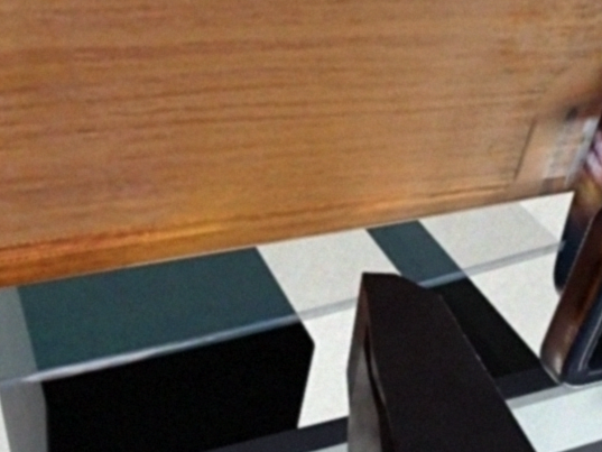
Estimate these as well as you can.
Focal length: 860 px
**Camera-to-spot at (351,317) range?
A: 3.106 m B: 1.417 m**
B: 1.417 m

**Find the distance between the spot at (573,270) and the camera.
A: 0.251 m B: 0.484 m**
A: 0.251 m

**Q: distance between the spot at (596,313) and the spot at (471,398)?
A: 0.161 m B: 0.074 m C: 0.034 m D: 0.016 m**
A: 0.161 m

